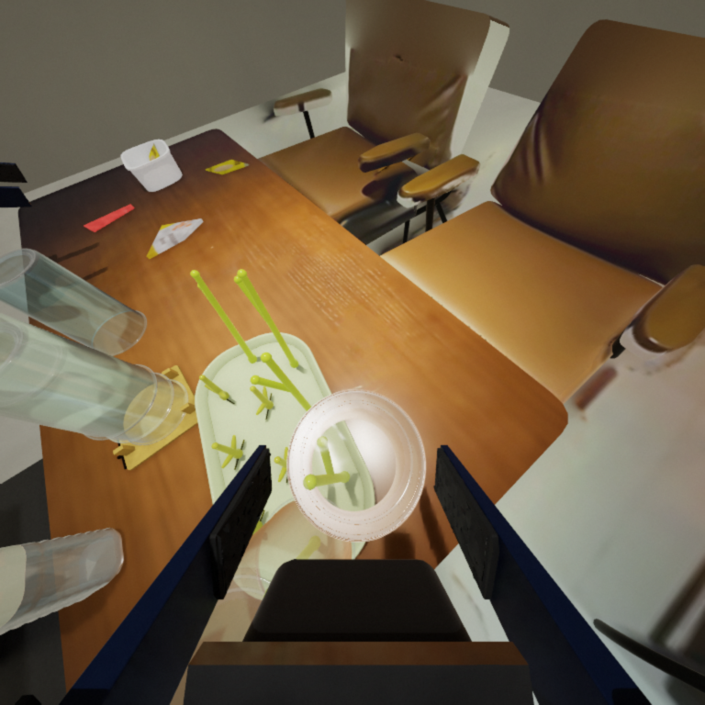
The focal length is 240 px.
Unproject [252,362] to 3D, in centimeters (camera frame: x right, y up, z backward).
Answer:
(-14.3, -1.4, -34.7)

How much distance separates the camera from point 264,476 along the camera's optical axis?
4.67 inches

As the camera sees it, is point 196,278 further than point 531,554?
Yes

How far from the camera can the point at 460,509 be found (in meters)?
0.099

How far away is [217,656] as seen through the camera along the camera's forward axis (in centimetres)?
2.0

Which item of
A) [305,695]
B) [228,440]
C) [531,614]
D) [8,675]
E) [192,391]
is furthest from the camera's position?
[8,675]

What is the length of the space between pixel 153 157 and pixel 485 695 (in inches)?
38.96

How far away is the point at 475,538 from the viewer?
8.5 cm

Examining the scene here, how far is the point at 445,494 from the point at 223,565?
0.305ft

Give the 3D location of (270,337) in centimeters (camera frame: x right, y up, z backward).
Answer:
(-12.3, 2.3, -36.3)

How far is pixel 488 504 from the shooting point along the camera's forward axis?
8.8 centimetres

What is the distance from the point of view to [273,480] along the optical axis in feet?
0.908

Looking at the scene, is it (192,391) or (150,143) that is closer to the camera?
(192,391)

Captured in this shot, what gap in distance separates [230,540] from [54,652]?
75.9 cm

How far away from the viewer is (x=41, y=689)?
0.410m

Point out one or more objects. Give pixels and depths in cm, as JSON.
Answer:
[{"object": "clear plastic bottle", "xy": [61, 563], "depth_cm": 22.4}, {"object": "clear plastic cup", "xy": [53, 388], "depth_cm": 21.1}, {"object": "yellow cup holder", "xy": [137, 458], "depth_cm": 32.1}, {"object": "white plastic bin", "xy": [132, 159], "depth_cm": 64.4}]

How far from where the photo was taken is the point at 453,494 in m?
0.105

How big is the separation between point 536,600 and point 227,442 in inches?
12.60
